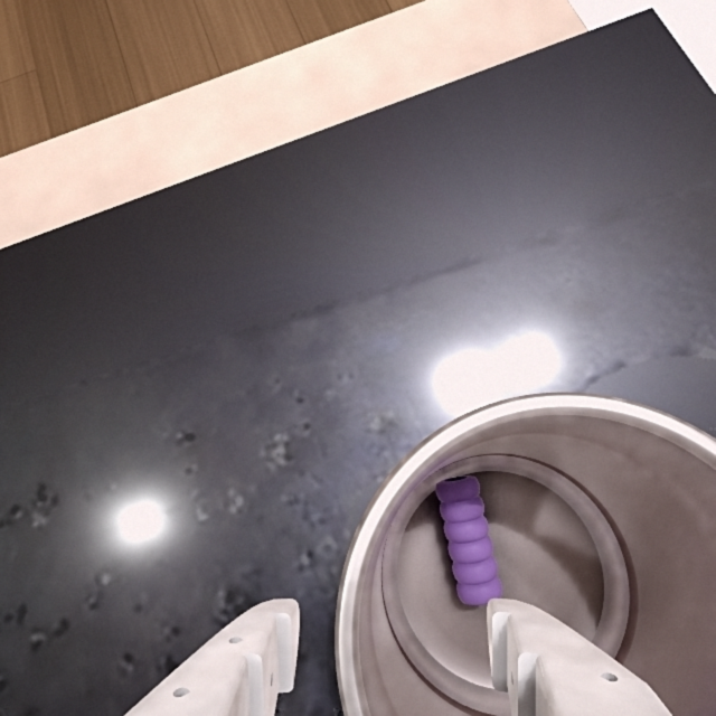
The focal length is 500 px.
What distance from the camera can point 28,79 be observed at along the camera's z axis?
1.251 meters

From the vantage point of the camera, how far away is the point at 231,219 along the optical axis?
23.0 centimetres

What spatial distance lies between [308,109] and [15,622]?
25.0 cm

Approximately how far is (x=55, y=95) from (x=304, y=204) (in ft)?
4.446

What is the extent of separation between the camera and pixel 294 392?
20.5 cm

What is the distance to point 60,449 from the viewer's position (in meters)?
0.207

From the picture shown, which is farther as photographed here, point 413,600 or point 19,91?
point 19,91

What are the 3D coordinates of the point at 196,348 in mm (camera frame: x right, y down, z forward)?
(-69, -4, 214)

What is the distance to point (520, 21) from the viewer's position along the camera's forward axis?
0.248 meters

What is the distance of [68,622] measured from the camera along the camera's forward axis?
188 millimetres

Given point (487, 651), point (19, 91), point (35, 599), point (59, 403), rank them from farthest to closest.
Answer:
point (19, 91), point (59, 403), point (35, 599), point (487, 651)

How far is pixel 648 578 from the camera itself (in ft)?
0.475

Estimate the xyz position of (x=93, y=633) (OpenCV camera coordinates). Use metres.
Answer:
(-0.098, 0.102, 0.186)

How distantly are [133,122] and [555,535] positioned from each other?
0.264 m

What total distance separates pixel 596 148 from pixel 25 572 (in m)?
0.295

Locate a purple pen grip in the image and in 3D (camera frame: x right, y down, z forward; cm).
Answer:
[467, 523], at (3.4, 5.1, 15.6)

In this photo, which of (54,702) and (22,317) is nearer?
(54,702)

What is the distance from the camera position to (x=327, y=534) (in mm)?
189
